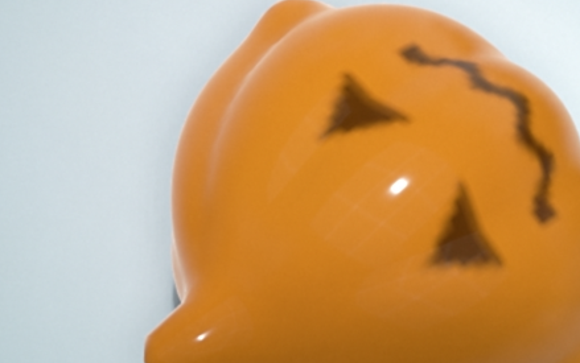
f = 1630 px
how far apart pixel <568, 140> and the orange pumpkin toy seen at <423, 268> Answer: 17mm
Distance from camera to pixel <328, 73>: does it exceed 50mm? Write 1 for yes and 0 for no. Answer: 1
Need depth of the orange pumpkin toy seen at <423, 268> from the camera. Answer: 114mm
